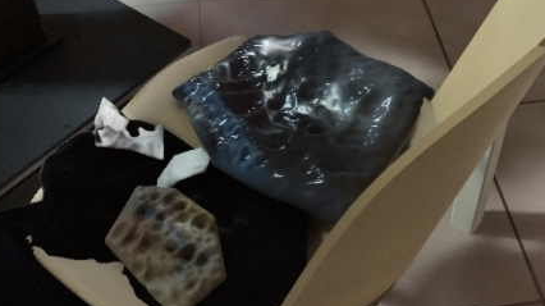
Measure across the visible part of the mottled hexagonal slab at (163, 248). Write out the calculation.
Actual span ≈ 10.0 cm
Edge pixels: (134, 275), (206, 211)
Apparent span = √((206 − 134)² + (275 − 211)²) = 96 px
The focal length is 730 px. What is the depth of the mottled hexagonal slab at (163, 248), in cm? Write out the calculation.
Distance from the camera = focal length × actual span ÷ apparent span = 730 × 10.0 ÷ 96 = 76.0 cm
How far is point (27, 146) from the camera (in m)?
1.16
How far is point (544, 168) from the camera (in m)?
1.45
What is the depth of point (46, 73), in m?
1.28
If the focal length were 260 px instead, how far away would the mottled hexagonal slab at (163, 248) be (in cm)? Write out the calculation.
Distance from the camera = focal length × actual span ÷ apparent span = 260 × 10.0 ÷ 96 = 27.1 cm
